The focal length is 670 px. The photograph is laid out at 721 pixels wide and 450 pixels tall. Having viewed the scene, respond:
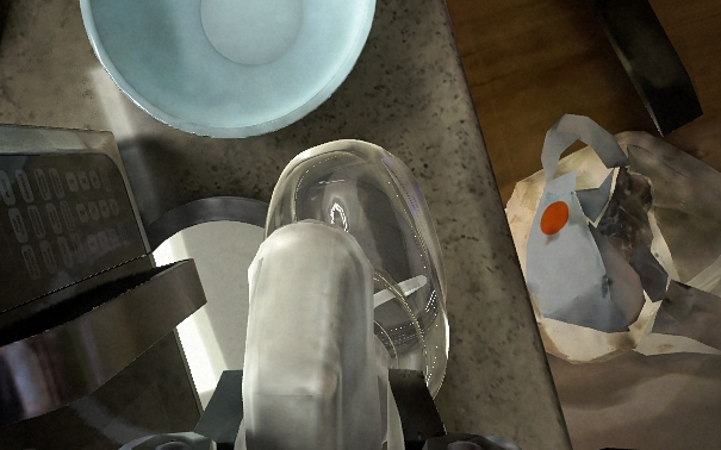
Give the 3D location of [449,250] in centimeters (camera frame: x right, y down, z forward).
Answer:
(6.6, 1.9, 49.9)

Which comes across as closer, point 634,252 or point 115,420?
point 115,420

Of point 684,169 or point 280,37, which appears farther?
point 684,169

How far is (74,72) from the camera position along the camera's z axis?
0.50 metres

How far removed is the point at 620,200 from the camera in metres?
1.03

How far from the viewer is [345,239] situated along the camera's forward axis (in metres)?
0.13

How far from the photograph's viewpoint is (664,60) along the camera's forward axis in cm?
115.8

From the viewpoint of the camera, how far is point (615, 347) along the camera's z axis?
1.05 metres

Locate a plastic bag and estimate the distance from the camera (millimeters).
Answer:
[651,216], 1017 millimeters

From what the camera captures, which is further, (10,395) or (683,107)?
(683,107)

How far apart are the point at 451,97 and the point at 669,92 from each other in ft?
2.72

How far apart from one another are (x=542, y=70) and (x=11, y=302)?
3.922 ft

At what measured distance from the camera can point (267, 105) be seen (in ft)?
1.50

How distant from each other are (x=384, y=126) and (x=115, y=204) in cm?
19.6

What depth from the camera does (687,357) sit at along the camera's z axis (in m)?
1.04

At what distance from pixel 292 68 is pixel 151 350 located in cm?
21.6

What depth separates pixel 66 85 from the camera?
50.0 centimetres

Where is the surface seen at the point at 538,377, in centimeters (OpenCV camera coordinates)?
(13.3, 11.5, 50.5)
